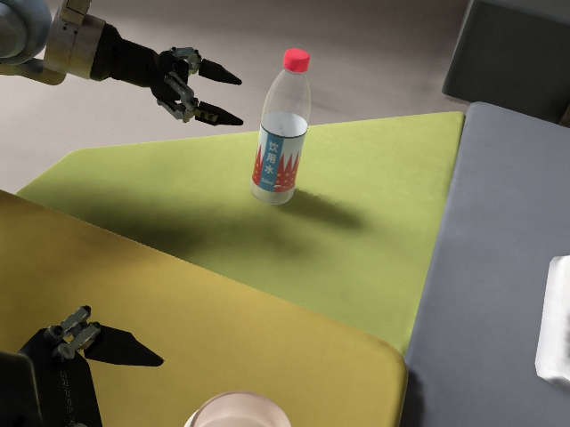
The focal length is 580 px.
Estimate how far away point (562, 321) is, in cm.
74.9
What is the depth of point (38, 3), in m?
0.66
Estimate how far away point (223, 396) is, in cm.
44.7
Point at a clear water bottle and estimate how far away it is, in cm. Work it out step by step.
Pixel: (281, 111)
Endpoints: (260, 131), (304, 140)
Apparent size = √((304 - 260)² + (140 - 131)²) = 45 px
Real size ≈ 6.2 cm
Distance from the camera = focal length × real size / apparent size = 580 × 6.2 / 45 = 79.9 cm
